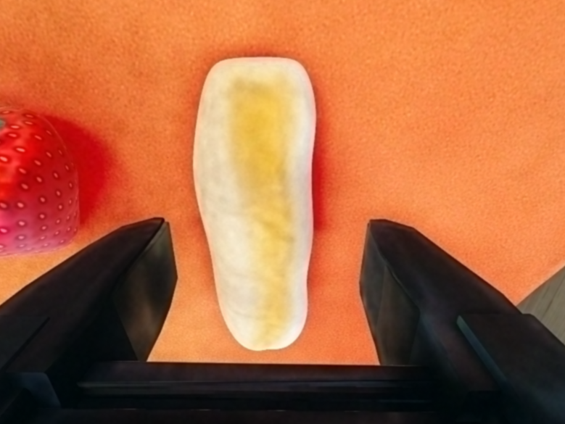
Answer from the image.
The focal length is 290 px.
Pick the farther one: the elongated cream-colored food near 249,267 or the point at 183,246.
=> point at 183,246
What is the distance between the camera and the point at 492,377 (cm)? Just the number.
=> 3.7
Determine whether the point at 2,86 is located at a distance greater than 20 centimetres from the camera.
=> No
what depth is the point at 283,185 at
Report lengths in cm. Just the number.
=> 7.4
